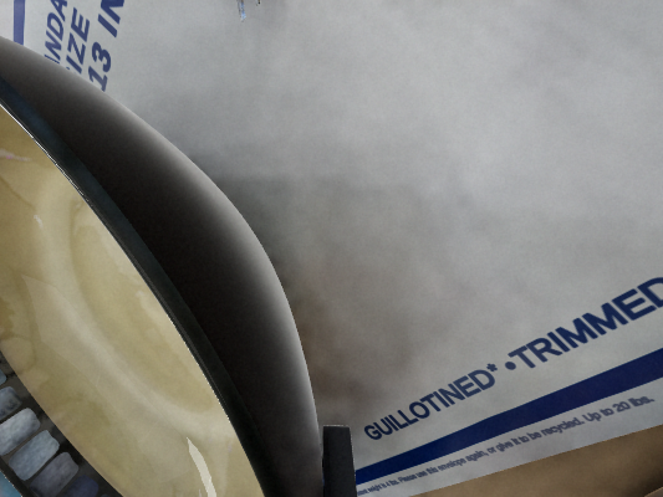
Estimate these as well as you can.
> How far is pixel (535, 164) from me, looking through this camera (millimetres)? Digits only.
89
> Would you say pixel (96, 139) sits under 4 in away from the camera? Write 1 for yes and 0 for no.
1
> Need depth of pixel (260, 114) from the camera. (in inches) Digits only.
4.6
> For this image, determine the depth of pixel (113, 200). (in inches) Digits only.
2.1
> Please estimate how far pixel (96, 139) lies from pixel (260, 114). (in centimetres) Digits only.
6.2
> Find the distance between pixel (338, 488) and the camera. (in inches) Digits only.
3.4
